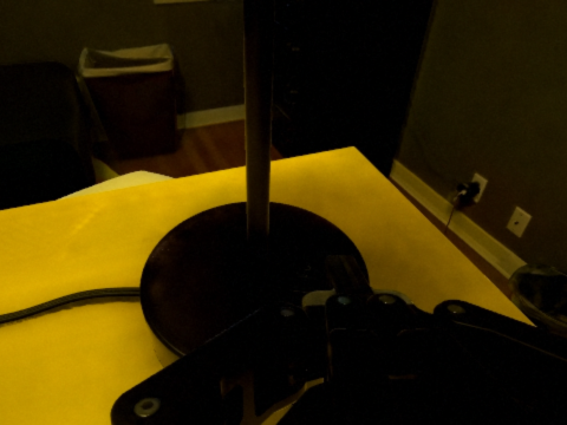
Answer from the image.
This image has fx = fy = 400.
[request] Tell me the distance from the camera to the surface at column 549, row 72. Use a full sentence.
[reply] From the lens, the surface at column 549, row 72 is about 1.42 m away.
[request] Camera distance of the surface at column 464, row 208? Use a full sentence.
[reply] The distance from the camera to the surface at column 464, row 208 comes out to 1.91 m.
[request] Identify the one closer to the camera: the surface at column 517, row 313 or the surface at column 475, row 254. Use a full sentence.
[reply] Between the surface at column 475, row 254 and the surface at column 517, row 313, the nearer to the camera turns out to be the surface at column 517, row 313.
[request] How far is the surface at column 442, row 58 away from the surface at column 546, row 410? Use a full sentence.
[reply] Measured in 3D, the distance from the surface at column 442, row 58 to the surface at column 546, row 410 is 1.98 m.
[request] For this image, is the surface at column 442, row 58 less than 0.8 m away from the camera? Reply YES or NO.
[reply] NO
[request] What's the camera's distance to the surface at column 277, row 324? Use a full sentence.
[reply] The photo places the surface at column 277, row 324 at a depth of 0.11 m.
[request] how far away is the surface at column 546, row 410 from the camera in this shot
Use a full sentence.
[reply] In camera coordinates, the surface at column 546, row 410 has a depth of 0.11 m.
